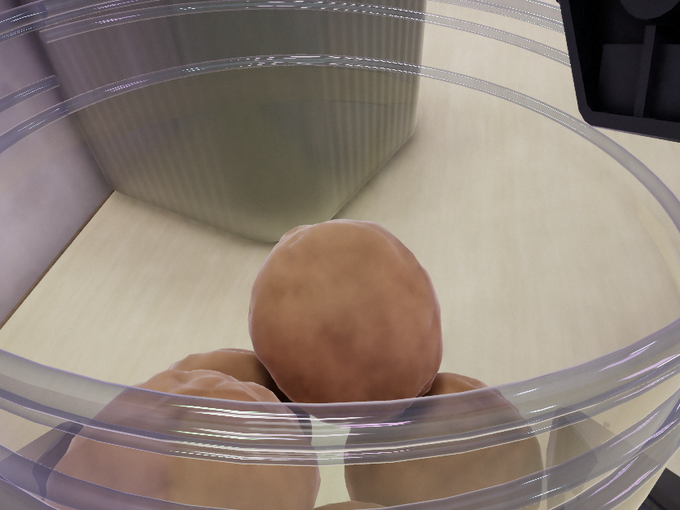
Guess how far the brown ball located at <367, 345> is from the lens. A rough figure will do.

Around 3 in.

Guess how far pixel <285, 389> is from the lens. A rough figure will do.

Around 4 in.

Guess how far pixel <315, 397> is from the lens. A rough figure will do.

Around 4 in.

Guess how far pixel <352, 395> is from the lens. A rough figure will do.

Around 4 in.

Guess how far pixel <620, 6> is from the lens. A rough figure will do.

Around 2 in.

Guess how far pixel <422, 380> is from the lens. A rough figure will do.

Around 4 in.

